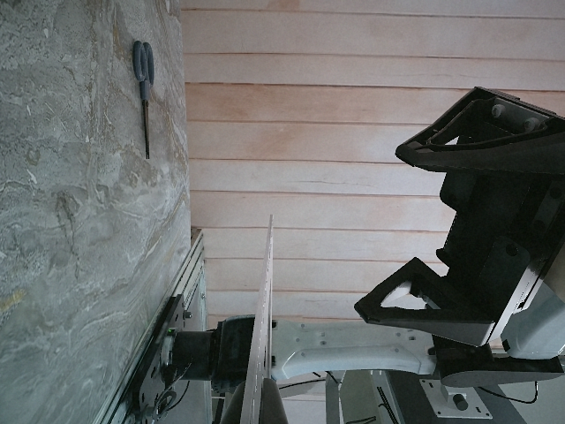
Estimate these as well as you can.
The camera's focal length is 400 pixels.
1. Please tell me the depth of the spot at x=116, y=141 as seen from the camera. Give it in cm.
39.1 centimeters
2. Please tell me the depth of the clear set square located at x=250, y=394 as seen from the camera. Give it in cm.
7.9 centimeters
3. Please tell me the depth of the scissors located at x=144, y=63 as seen from the camera. Give it in cm.
44.2 centimeters
4. Please tell me the depth of the spot at x=48, y=221 as seen from the camera. Give it in cm.
28.3 centimeters
5. Please tell me the depth of the spot at x=407, y=327 as seen from the camera. Give it in cm.
22.9 centimeters
